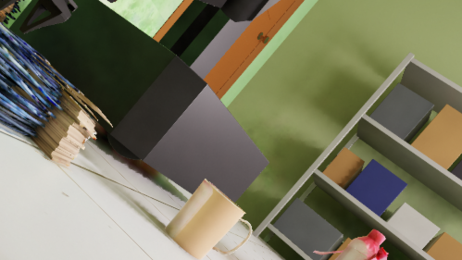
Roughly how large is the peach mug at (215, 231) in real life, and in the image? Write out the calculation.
Physical span: about 10.7 cm
Edges: (184, 205), (237, 249)
Apparent span = sqrt((237 - 184)^2 + (249 - 205)^2) = 69 px
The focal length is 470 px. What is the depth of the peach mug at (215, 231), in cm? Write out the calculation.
Distance from the camera = focal length * physical span / apparent span = 470 * 10.7 / 69 = 72.9 cm
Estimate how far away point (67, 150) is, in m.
0.584
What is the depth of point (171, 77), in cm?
94.6
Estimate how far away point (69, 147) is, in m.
0.590
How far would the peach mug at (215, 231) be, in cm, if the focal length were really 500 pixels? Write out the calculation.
Distance from the camera = focal length * physical span / apparent span = 500 * 10.7 / 69 = 77.5 cm
